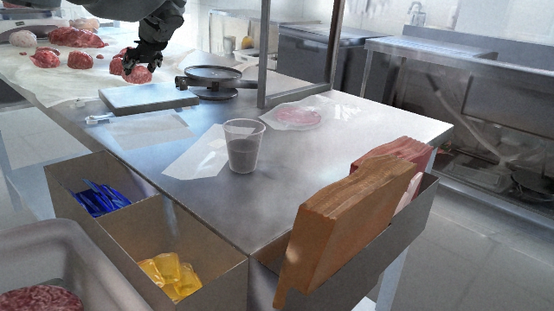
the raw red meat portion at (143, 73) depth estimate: 103.0 cm
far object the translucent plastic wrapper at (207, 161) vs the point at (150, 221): the translucent plastic wrapper at (207, 161)
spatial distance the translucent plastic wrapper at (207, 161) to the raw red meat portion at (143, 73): 50.0 cm
